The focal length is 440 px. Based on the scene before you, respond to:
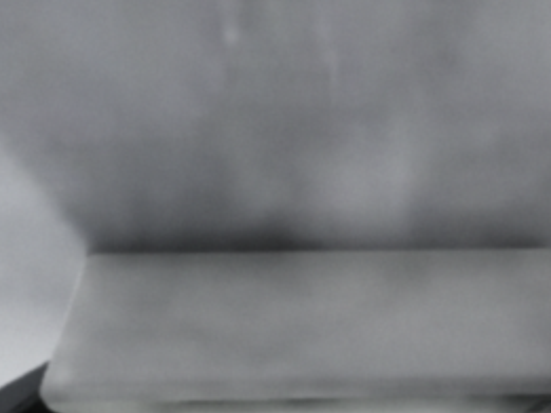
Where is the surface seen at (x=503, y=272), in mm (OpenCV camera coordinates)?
(39, 12, 69)

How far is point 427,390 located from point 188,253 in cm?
4.6

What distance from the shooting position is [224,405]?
0.065m

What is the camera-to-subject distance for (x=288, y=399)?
0.062 m

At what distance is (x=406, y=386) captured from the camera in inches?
2.33

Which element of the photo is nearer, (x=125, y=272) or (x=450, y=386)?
(x=450, y=386)

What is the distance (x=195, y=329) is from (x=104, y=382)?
0.014 m

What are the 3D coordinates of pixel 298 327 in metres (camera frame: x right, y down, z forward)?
(0.004, 0.020, 0.067)

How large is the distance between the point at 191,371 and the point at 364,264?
3.3 centimetres

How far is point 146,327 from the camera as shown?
71mm

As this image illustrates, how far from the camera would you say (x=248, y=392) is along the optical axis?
0.205ft

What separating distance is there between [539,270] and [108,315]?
7.2 centimetres

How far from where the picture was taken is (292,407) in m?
0.065

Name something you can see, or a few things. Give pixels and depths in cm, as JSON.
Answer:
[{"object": "white power strip", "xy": [167, 331], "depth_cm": 7.0}]

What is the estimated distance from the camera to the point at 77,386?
66mm

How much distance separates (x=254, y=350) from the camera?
6.6cm
